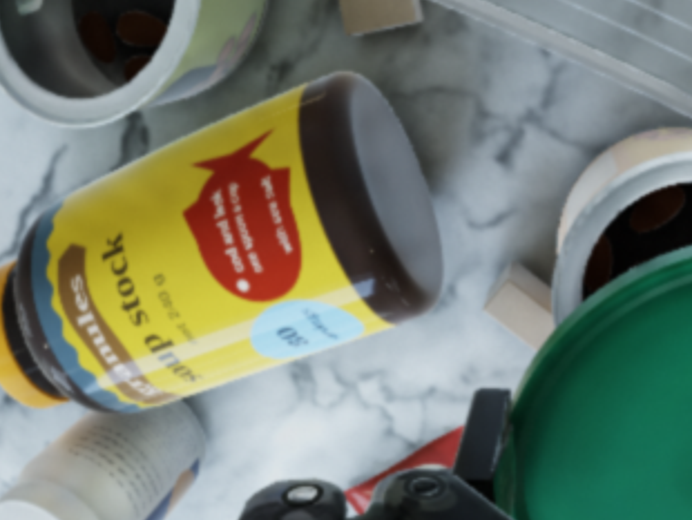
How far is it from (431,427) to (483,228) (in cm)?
8.2

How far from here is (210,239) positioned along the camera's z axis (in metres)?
0.24

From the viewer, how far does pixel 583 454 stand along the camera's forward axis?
0.14 m

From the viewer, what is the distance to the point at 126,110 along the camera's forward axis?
253 millimetres

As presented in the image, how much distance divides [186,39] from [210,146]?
32 mm

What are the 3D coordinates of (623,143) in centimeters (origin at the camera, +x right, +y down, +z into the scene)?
(9.0, -3.9, 26.7)

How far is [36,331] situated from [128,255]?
45 millimetres

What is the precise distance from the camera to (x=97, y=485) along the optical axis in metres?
0.28

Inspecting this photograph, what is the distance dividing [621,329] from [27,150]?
0.28 meters

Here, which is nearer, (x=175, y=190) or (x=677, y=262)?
(x=677, y=262)

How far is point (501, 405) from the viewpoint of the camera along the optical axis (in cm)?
14.3

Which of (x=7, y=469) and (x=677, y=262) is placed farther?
(x=7, y=469)

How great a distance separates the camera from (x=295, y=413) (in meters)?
0.34

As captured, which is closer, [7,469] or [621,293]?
[621,293]

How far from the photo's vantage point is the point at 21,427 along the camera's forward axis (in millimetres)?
380

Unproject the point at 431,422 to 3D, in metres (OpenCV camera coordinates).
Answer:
(0.033, 0.063, 0.325)

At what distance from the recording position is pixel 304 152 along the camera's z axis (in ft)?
0.75
